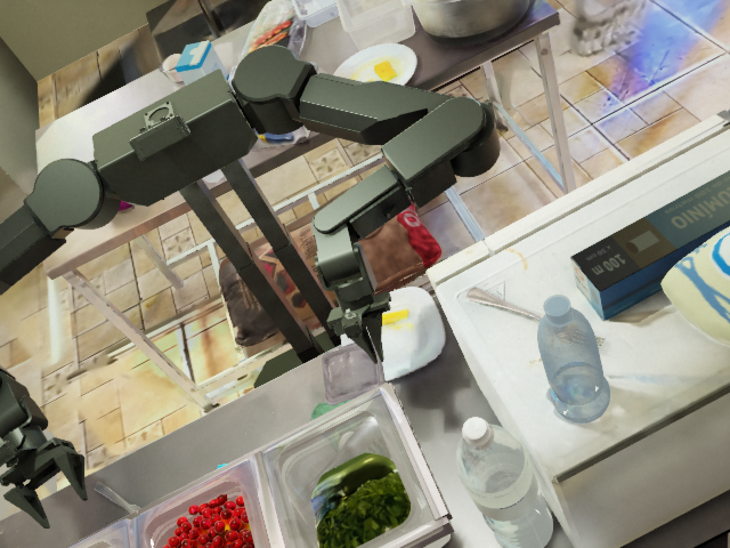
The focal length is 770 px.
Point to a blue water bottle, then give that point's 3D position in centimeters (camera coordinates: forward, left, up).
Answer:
(577,375), at (83.7, -23.2, -11.0)

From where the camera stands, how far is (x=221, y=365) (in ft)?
9.33

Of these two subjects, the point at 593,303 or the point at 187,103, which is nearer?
the point at 593,303

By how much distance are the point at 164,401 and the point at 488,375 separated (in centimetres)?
205.3

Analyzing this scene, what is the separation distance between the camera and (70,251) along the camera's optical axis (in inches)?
83.55

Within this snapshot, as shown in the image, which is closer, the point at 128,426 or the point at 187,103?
the point at 187,103

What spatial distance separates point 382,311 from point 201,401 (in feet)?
5.24

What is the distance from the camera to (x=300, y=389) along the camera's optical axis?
1.48 m

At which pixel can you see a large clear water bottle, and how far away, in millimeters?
(521, 505), 1017 millimeters

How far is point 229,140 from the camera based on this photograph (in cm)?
135.1

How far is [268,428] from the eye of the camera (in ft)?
4.75

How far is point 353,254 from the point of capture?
1193 mm

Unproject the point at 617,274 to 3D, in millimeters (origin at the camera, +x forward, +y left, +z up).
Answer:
(960, -316, -1)

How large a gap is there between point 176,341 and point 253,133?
5.883ft

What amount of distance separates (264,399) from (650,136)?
1.97 m

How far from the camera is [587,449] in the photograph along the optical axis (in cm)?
90.4

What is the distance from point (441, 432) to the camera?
1.32 metres

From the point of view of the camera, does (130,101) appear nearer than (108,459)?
Yes

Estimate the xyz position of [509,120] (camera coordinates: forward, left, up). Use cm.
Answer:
(293.2, -55.1, 58.5)
